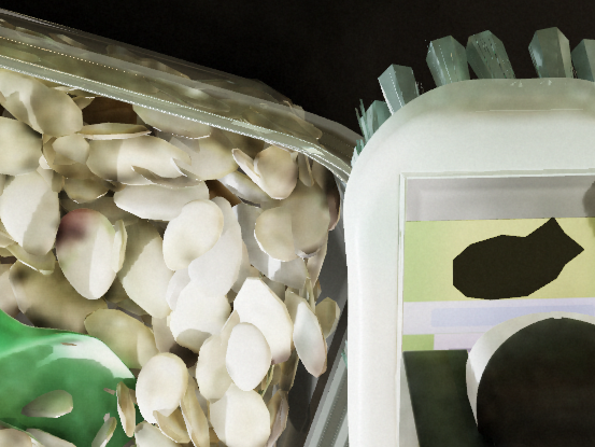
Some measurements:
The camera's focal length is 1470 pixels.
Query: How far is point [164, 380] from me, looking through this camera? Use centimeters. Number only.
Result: 32.5
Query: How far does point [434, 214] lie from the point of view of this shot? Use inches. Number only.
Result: 6.7
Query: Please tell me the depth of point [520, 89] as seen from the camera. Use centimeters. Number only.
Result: 16.8
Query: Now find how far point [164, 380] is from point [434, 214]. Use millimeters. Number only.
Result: 164
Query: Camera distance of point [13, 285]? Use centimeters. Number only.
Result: 32.4
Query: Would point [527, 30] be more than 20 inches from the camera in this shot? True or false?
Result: false
